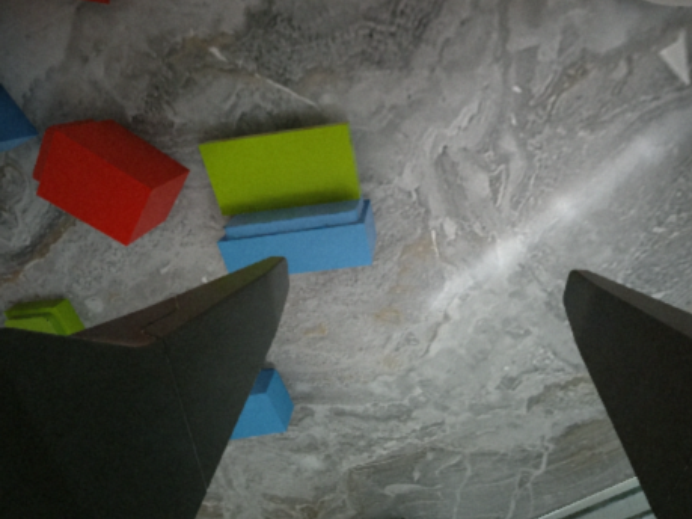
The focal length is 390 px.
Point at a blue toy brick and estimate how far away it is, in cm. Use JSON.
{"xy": [303, 248], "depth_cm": 16.6}
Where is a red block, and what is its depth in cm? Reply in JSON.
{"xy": [88, 151], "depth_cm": 15.1}
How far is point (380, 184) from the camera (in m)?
0.183
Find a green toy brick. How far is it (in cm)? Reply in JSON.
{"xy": [309, 171], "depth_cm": 16.8}
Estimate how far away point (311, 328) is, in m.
0.224
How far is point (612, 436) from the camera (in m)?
0.253
